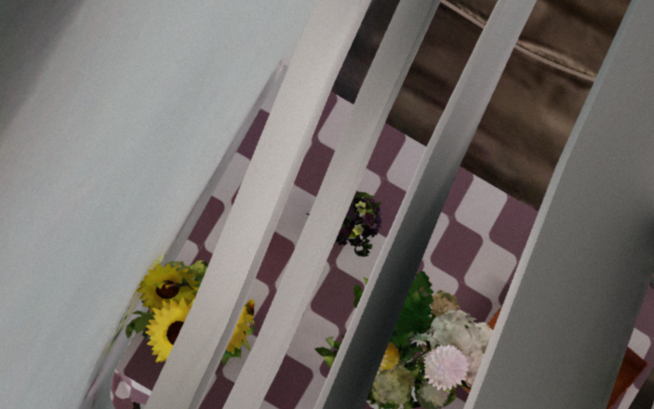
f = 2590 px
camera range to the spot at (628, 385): 4.48 m.
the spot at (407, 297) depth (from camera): 4.17 m.
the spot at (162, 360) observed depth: 4.31 m.
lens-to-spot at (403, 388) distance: 4.14 m.
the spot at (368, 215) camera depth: 4.39 m.
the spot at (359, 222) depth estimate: 4.38 m.
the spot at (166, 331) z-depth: 4.32 m.
